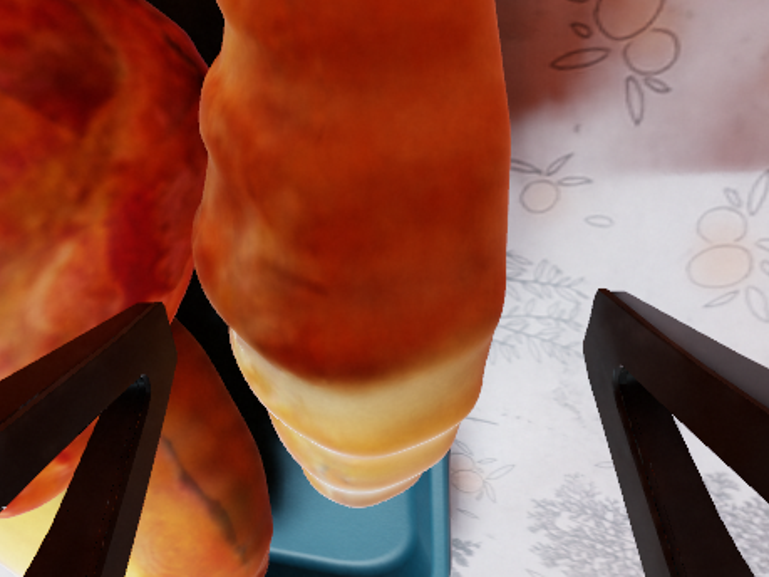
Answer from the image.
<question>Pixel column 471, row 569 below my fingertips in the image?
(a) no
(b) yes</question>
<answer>b</answer>
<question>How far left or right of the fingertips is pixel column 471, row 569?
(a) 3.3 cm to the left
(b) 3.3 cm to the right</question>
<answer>b</answer>
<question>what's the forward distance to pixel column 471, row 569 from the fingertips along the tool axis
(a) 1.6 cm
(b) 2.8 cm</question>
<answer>a</answer>
